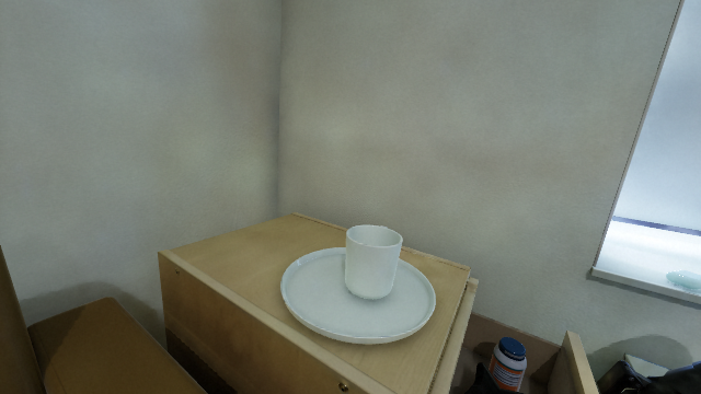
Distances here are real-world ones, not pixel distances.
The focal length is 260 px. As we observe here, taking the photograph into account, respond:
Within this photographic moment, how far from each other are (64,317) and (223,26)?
0.755 meters

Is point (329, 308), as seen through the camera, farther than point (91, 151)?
No

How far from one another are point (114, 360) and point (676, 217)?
4.204ft

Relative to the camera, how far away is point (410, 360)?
32.3 centimetres

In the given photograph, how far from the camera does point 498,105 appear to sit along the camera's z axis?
0.587m

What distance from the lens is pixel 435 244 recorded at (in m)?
0.715

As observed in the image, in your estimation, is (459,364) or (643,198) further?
(643,198)

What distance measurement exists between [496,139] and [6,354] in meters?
0.850

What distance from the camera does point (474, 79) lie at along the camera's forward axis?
0.605 m

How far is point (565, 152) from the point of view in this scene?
537 mm

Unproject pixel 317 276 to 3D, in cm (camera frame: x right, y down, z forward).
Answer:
(-6.2, 14.6, 47.2)

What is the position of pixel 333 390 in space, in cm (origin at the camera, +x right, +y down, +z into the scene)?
(-2.0, 23.0, 30.4)

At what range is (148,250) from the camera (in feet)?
2.222

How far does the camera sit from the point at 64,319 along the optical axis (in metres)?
0.396

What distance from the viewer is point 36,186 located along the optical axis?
0.495m

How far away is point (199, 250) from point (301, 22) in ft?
2.506

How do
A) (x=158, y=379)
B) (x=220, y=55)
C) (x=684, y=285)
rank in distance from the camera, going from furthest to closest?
(x=220, y=55) → (x=684, y=285) → (x=158, y=379)
